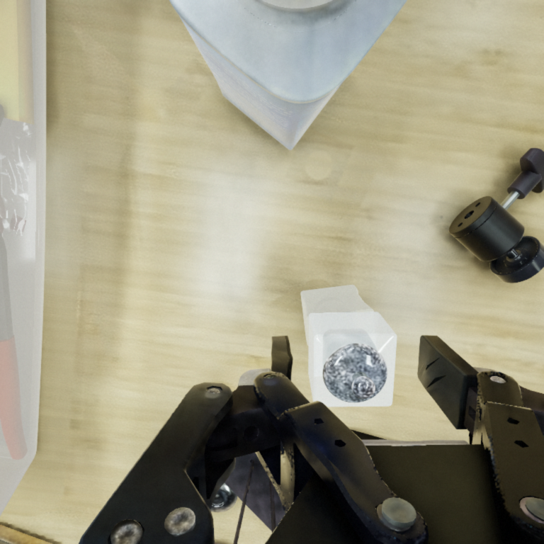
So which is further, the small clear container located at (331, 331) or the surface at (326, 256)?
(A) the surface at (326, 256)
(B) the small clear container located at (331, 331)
(A)
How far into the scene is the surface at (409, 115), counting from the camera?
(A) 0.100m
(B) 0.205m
(B)
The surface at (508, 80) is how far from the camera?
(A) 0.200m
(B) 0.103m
(A)
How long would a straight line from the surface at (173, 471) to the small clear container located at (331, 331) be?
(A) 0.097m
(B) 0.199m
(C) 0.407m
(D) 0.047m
(A)
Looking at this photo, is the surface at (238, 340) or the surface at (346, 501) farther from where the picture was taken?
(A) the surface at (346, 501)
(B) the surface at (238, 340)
(B)
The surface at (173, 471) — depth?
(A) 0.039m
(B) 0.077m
(B)
